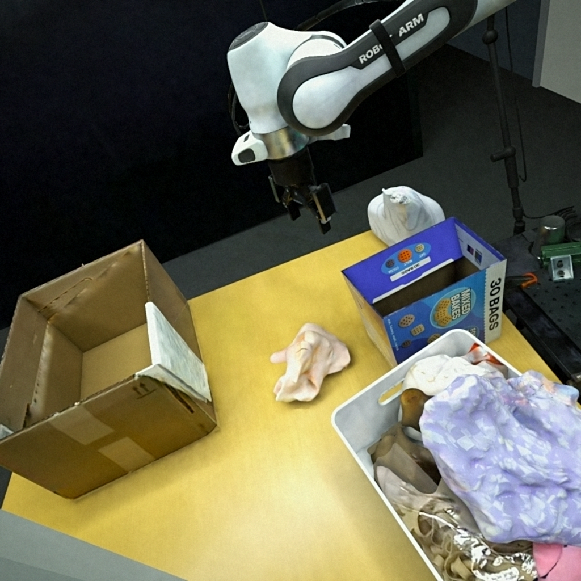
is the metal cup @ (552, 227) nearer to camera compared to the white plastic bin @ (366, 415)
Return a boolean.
false
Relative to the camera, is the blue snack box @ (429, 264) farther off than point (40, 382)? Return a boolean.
false
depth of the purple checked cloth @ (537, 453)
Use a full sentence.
The range from the camera to the purple checked cloth @ (537, 453) is 56 cm.
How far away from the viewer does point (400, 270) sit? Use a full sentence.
Point (400, 270) has a depth from the camera of 84 cm.
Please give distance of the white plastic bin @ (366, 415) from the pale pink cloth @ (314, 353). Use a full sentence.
The distance separating the white plastic bin @ (366, 415) and the pale pink cloth @ (314, 353) is roughly 19 cm.
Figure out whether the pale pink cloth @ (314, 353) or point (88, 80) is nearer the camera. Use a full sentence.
Looking at point (88, 80) and the pale pink cloth @ (314, 353), what sits nearer the lens is the pale pink cloth @ (314, 353).
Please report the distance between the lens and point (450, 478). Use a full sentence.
In this image, the depth of point (450, 478) is roughly 57 cm.
